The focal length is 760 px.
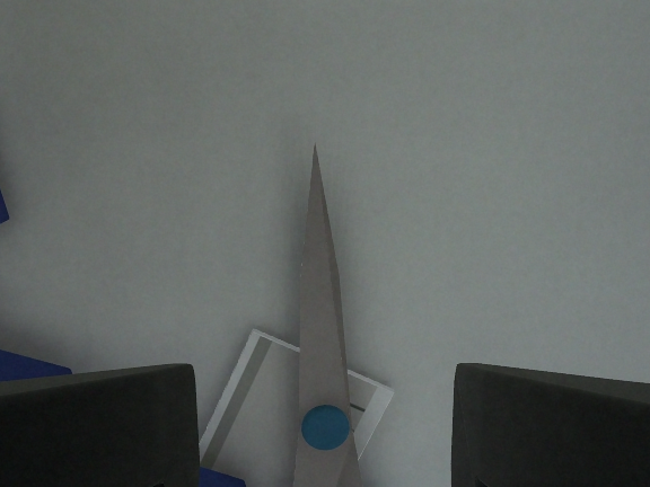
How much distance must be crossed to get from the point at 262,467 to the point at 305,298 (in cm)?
4.4

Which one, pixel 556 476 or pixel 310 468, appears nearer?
pixel 556 476

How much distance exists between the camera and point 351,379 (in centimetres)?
16.1

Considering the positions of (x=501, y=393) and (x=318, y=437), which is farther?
(x=318, y=437)

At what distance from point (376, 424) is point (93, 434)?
118mm

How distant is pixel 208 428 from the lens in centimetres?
16.5

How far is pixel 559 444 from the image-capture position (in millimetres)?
45

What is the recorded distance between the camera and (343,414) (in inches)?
6.12

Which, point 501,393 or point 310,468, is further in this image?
point 310,468

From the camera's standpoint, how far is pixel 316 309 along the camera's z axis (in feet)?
0.491

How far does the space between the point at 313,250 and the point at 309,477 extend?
0.163ft

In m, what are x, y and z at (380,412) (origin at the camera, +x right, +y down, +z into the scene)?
(0.012, 0.036, 0.163)

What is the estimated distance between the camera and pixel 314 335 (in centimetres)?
15.1

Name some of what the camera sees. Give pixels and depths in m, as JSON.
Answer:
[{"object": "blue handled scissors", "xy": [321, 441], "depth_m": 0.156}]

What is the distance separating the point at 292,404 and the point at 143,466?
0.102 metres

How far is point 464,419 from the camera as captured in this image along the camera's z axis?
0.075 meters

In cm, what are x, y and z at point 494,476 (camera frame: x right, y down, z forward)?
(1.4, 1.9, 6.1)

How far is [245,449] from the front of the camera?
16.6 centimetres
